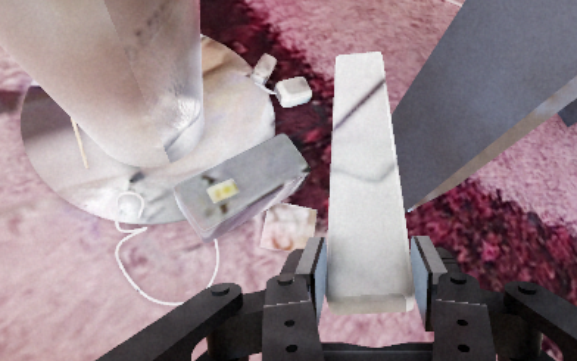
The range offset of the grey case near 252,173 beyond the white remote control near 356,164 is 39.5 centimeters.
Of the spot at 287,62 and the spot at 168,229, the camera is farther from the spot at 287,62.
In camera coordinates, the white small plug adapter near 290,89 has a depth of 72.8 centimeters.
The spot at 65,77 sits 41.6 centimeters from the camera.
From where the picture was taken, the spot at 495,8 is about 35.2 centimeters away.
